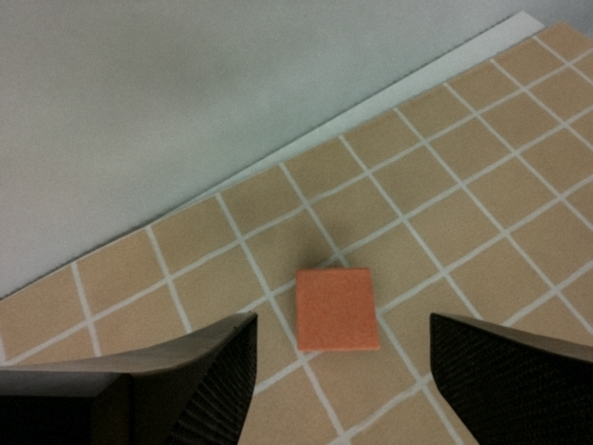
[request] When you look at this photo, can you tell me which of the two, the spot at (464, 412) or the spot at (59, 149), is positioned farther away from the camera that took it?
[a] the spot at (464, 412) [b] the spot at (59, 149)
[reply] b
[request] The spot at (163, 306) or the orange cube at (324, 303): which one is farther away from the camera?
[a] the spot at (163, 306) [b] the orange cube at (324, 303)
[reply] a
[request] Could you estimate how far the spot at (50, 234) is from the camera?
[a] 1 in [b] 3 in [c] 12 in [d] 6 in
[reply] d
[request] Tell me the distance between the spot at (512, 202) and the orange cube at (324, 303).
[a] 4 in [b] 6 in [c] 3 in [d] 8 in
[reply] b
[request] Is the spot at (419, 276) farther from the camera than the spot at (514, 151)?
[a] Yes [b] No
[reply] b
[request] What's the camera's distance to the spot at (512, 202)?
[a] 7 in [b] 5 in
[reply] a
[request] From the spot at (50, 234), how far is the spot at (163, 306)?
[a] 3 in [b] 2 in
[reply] a
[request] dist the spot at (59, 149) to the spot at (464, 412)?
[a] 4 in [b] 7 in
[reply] b
